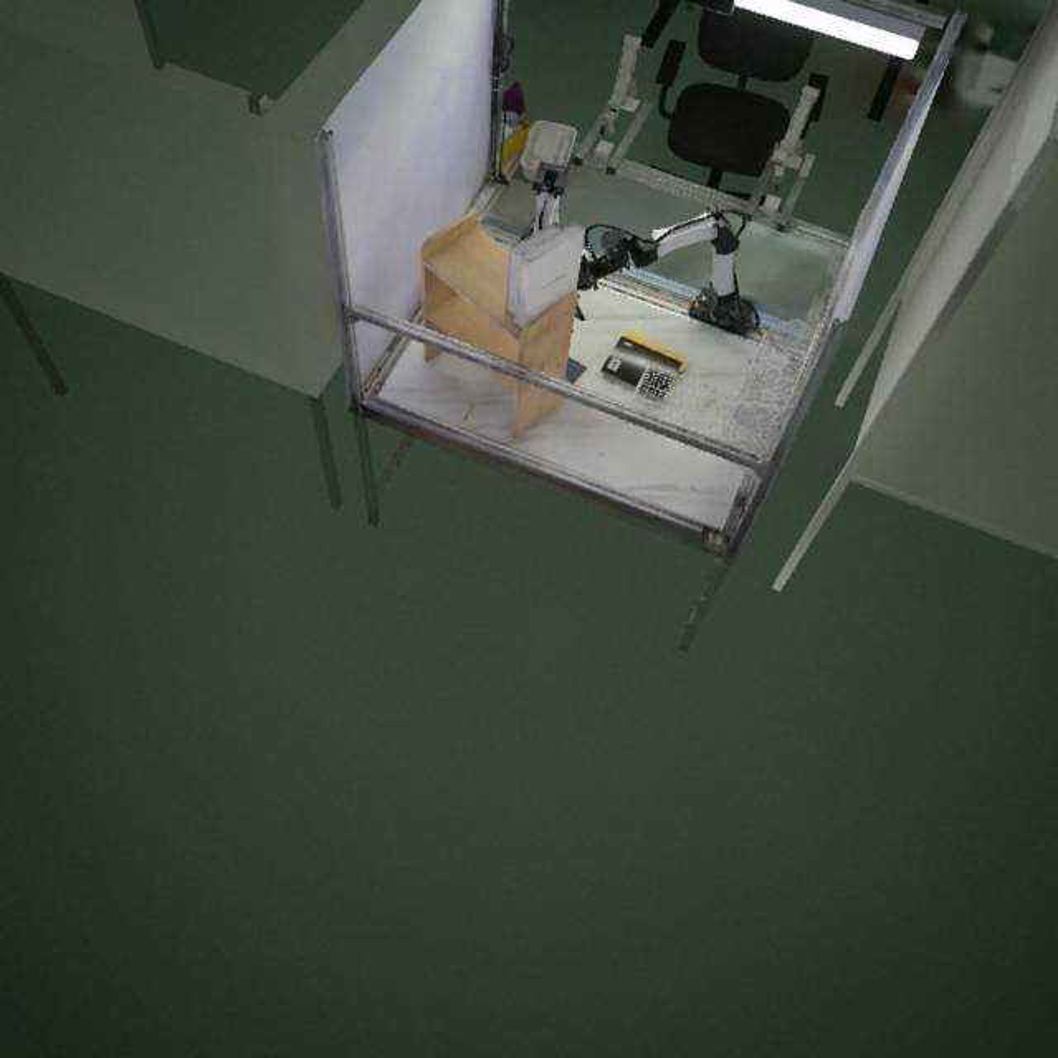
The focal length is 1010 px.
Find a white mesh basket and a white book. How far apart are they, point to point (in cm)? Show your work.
White mesh basket: pixel (766, 433), depth: about 266.3 cm
White book: pixel (559, 258), depth: about 246.5 cm
Offset in the image plane: about 68.8 cm
Depth offset = 266.3 - 246.5 = 19.8 cm
Straight-line distance = sqrt(offset in the image plane^2 + depth offset^2) = sqrt(68.8^2 + 19.8^2) = 71.6 cm
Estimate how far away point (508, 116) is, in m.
3.44
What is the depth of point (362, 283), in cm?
274.2
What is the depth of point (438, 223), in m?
3.10
